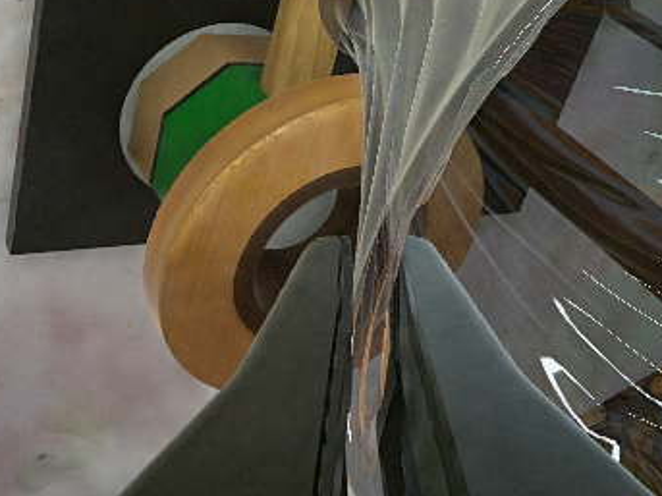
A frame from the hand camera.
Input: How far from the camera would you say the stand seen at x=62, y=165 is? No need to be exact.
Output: From the look of it, the stand seen at x=62, y=165 is 31 centimetres from the camera.
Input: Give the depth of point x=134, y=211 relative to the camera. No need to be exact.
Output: From the look of it, point x=134, y=211 is 34 centimetres from the camera.
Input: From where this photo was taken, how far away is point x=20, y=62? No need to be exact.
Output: The depth of point x=20, y=62 is 29 centimetres.
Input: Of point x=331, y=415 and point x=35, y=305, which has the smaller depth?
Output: Point x=331, y=415 and point x=35, y=305 differ in depth, and the closer of them is point x=331, y=415.
